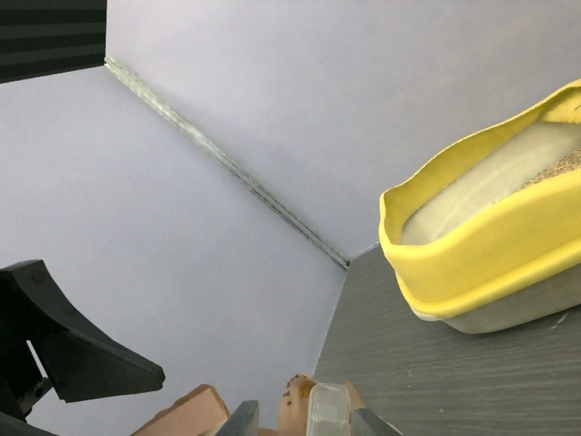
Which of pixel (573, 359) and pixel (377, 310) is the camera farther from? Return JSON.
=> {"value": "pixel (377, 310)"}
Does pixel (417, 259) appear deeper in the image than pixel (430, 219)? Return JSON.
=> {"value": false}
farther from camera: pixel (515, 204) than pixel (383, 350)? Return JSON.
=> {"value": false}
I want to know how far pixel (383, 350) is from pixel (542, 235). Answer in cm. Return JSON.
=> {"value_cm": 30.3}
